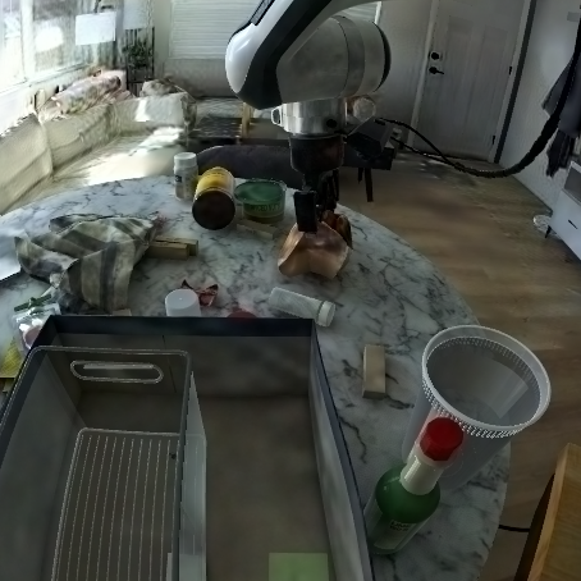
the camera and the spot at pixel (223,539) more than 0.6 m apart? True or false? false
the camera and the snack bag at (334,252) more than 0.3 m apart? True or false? true
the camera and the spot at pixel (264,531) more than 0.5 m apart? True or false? false
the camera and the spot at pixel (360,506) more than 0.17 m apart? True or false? true
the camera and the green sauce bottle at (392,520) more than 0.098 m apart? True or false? true
